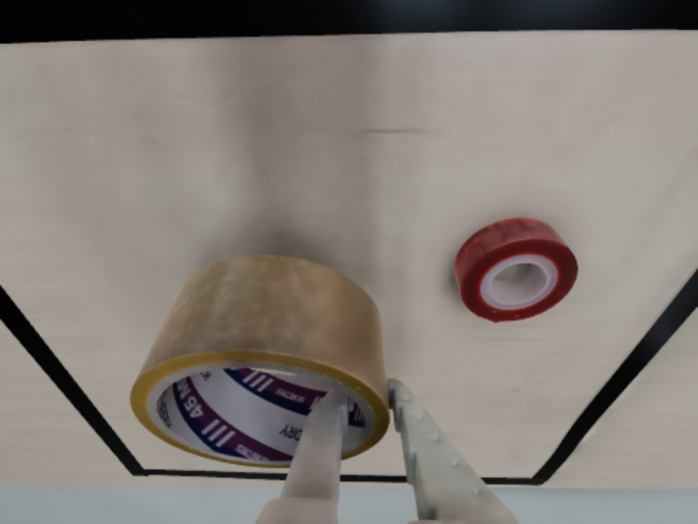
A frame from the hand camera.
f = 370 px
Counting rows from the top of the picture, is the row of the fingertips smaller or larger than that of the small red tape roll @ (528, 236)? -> larger
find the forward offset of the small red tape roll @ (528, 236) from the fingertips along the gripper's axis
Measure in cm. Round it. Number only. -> 4
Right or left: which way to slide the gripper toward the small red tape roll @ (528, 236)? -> right
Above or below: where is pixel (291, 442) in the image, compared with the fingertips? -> below
